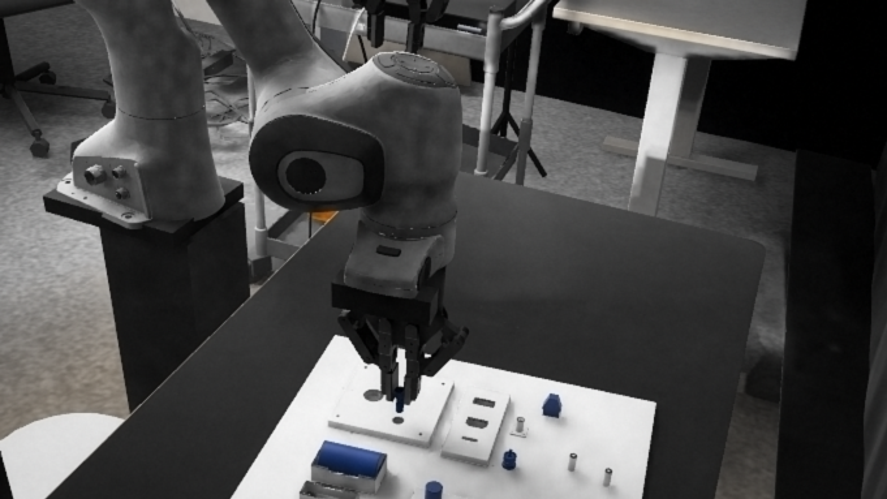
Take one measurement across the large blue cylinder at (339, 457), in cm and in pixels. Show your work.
True size ≈ 6.0 cm
Endpoints: (319, 453), (378, 466)
Size in pixels = √((378 - 319)² + (466 - 453)²) = 60 px
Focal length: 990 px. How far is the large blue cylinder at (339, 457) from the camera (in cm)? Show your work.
Depth = focal length · true size / size in pixels = 990 · 6.0 / 60 = 99.0 cm
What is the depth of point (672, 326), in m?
1.270
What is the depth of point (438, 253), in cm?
87.9
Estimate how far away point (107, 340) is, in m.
2.403
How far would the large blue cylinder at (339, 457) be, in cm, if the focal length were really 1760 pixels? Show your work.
Depth = focal length · true size / size in pixels = 1760 · 6.0 / 60 = 176.0 cm
